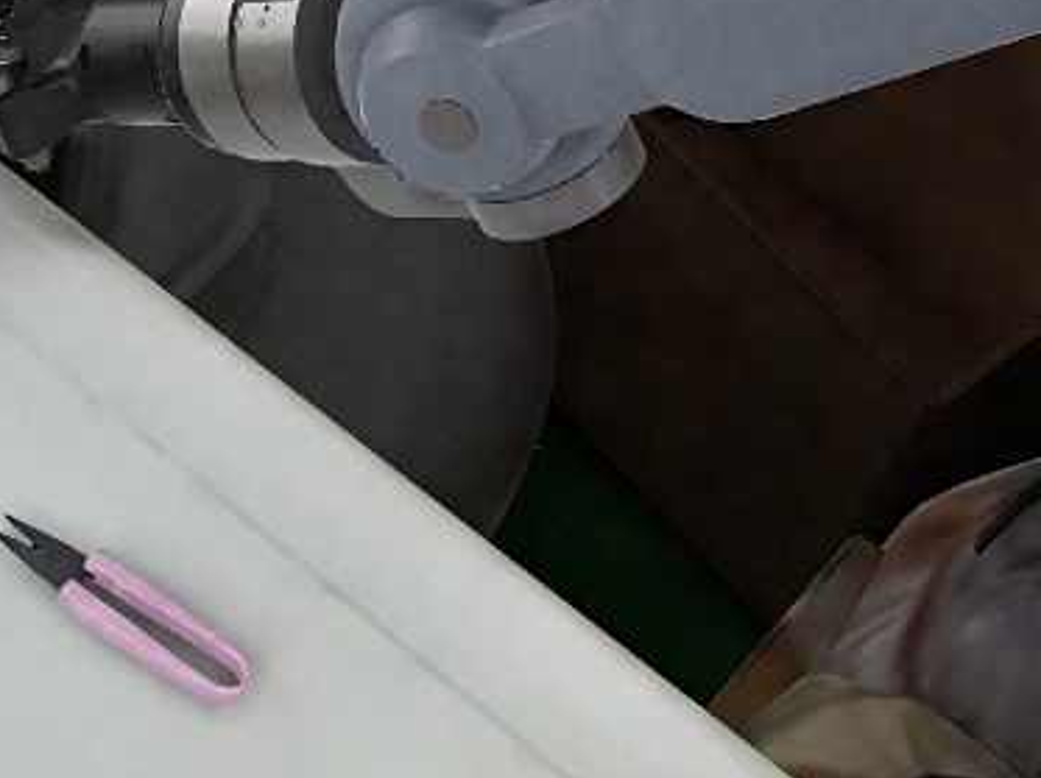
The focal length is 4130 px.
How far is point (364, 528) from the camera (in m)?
1.507
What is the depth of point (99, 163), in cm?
188.1
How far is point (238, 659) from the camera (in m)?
1.453
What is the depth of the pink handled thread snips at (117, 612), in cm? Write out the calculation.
True size ≈ 2.5 cm
Edges: (102, 635), (141, 577)
Apparent size = √((141 - 102)² + (635 - 577)²) = 70 px
Distance from the camera = focal length × true size / apparent size = 4130 × 2.5 / 70 = 147.5 cm
